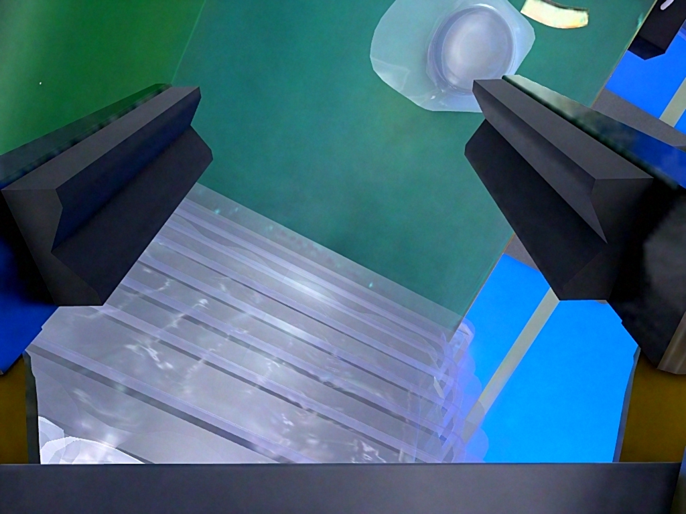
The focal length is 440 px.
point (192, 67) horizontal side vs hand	left
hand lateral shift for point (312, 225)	left 1.0 inches
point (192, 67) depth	12.9 inches
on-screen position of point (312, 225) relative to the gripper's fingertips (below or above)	below
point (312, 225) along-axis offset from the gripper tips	7.2 inches
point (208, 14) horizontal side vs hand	left
